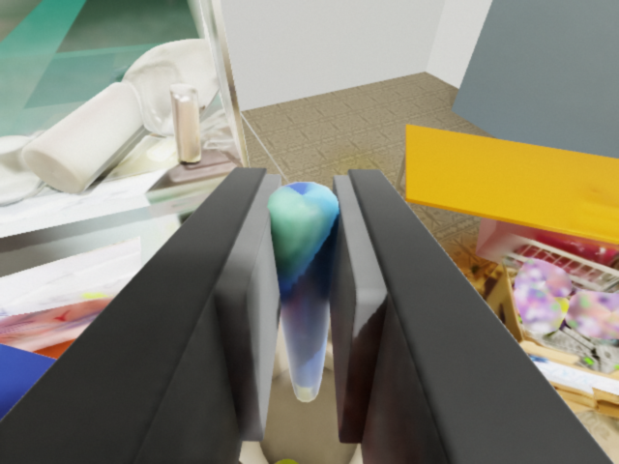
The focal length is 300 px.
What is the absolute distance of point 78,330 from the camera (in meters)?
0.215

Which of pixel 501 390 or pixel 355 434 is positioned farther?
pixel 355 434

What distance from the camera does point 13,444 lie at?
0.051 ft

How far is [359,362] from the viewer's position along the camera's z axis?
0.032 meters

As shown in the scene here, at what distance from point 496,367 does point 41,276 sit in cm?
16.0

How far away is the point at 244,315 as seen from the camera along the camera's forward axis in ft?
0.094

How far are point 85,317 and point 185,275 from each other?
23.6cm

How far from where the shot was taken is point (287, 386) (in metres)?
0.210

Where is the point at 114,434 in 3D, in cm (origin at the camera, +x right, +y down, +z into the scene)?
(-1.1, 1.1, 1.6)

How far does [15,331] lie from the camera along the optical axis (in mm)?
178

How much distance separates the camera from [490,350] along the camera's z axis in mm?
21

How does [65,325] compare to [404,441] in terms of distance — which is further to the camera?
[65,325]

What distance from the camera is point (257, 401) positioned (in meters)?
0.036

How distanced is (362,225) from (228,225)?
17 mm

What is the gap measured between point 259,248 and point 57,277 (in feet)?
0.444

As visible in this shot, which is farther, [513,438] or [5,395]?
[5,395]

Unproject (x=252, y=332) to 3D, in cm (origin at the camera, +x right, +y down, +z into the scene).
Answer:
(-0.6, 1.1, 3.2)
